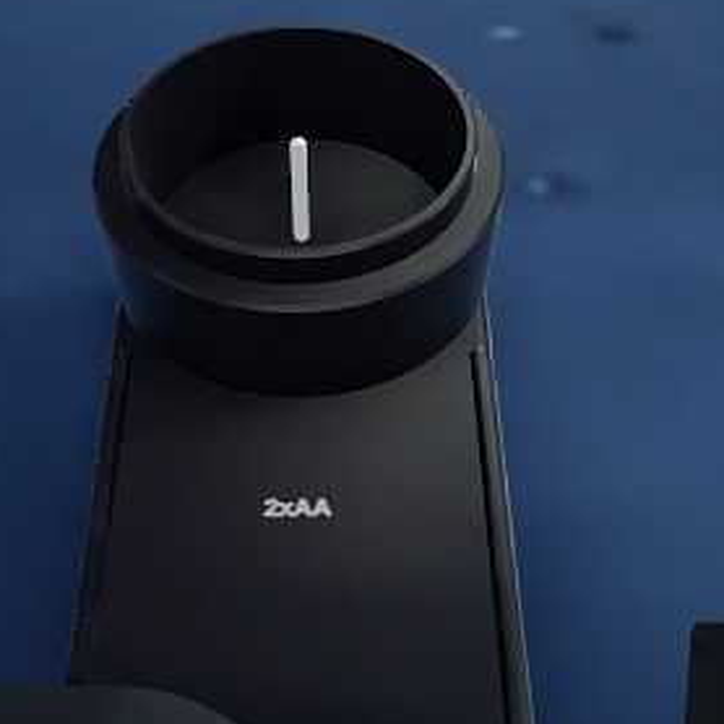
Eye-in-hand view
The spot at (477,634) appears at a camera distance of 14 cm.
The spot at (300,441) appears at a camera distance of 16 cm.
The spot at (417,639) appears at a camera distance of 14 cm.
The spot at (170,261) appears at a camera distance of 16 cm.
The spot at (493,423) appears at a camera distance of 16 cm.
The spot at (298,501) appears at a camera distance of 15 cm.
